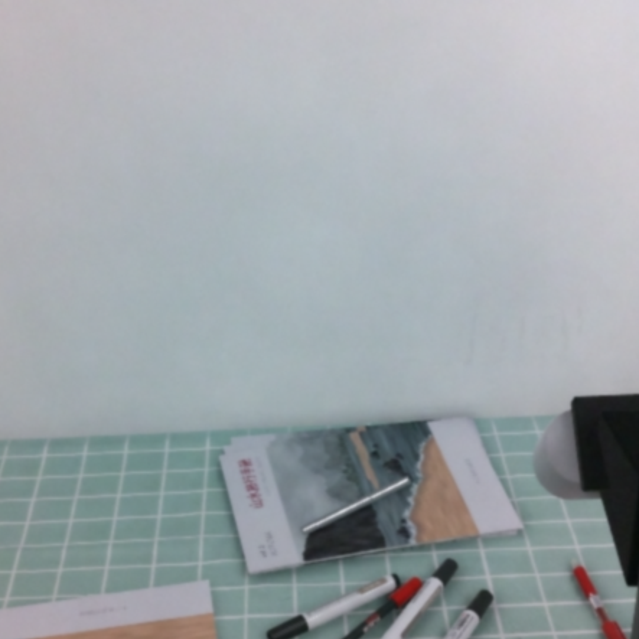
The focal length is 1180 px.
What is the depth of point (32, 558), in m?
1.211
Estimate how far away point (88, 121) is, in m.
1.195
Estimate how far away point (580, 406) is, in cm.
37.1
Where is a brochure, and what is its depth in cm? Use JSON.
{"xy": [312, 433], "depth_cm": 136.3}
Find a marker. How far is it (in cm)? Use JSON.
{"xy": [328, 610], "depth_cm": 109.8}
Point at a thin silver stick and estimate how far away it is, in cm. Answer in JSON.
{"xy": [403, 483], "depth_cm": 124.8}
